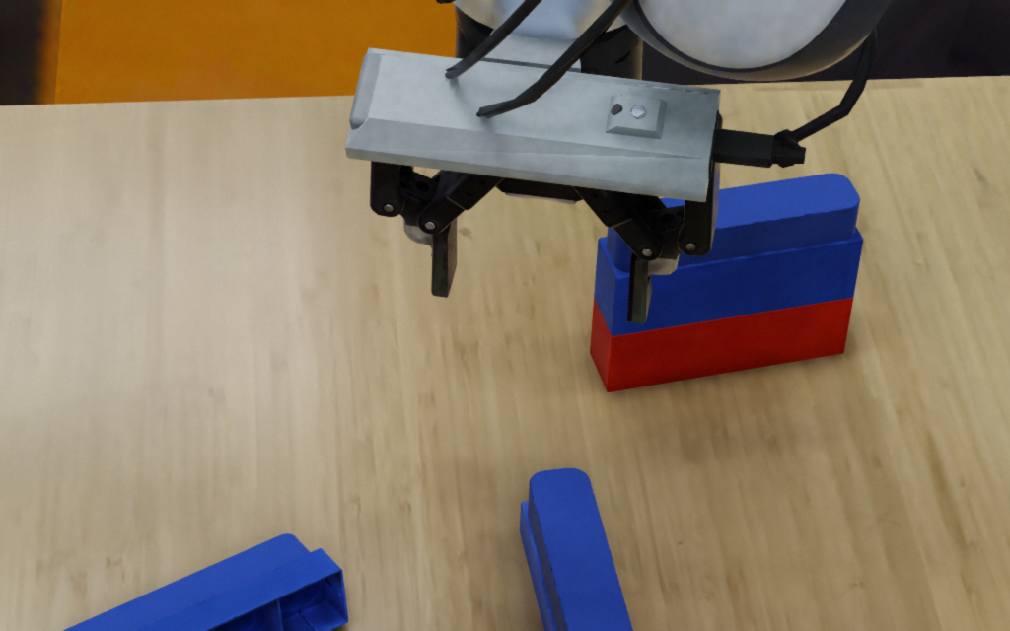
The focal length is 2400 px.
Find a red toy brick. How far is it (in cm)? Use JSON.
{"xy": [753, 343], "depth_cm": 119.6}
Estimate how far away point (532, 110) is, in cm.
86.3
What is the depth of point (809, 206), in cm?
115.3
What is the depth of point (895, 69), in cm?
274.0
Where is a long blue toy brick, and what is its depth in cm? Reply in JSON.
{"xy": [578, 563], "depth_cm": 105.2}
